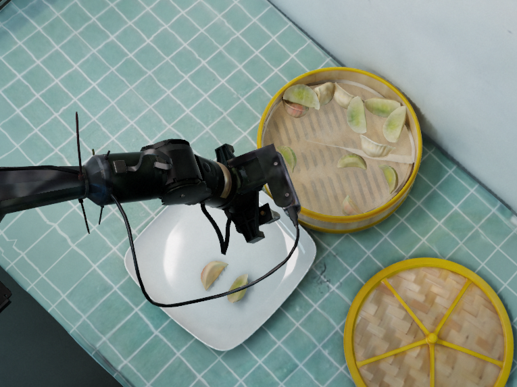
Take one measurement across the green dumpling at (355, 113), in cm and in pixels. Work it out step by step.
Real size ≈ 5.6 cm
Endpoints: (353, 98), (358, 132)
Size in pixels = √((358 − 353)² + (132 − 98)²) = 34 px
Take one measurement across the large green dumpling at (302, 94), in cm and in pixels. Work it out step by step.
Real size ≈ 5.3 cm
Endpoints: (286, 89), (318, 99)
Size in pixels = √((318 − 286)² + (99 − 89)²) = 34 px
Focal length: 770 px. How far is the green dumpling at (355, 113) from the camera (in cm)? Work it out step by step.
Distance = focal length × real size ÷ size in pixels = 770 × 5.6 ÷ 34 = 126.8 cm
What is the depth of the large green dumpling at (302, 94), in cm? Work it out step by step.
Distance = focal length × real size ÷ size in pixels = 770 × 5.3 ÷ 34 = 120.0 cm
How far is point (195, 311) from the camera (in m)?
1.161
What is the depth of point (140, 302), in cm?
116.6
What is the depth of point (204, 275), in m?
1.164
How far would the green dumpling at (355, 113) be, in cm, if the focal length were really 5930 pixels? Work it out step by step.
Distance = focal length × real size ÷ size in pixels = 5930 × 5.6 ÷ 34 = 976.7 cm
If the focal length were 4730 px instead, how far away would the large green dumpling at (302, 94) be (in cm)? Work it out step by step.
Distance = focal length × real size ÷ size in pixels = 4730 × 5.3 ÷ 34 = 737.3 cm
